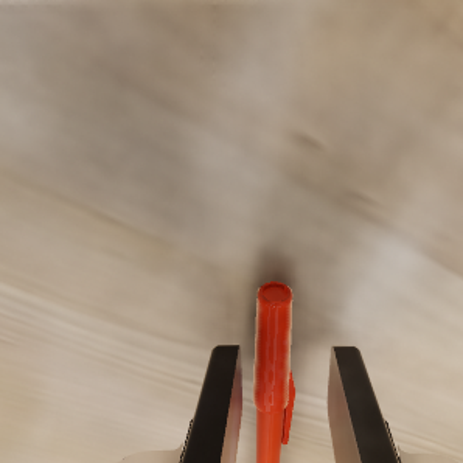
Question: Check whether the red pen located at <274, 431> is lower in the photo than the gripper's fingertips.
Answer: yes

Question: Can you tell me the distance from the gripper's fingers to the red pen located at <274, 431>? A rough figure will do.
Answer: about 1 inch

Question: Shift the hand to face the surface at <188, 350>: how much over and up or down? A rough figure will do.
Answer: 1 inch left; 0 inches up

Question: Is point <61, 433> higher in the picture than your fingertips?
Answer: no

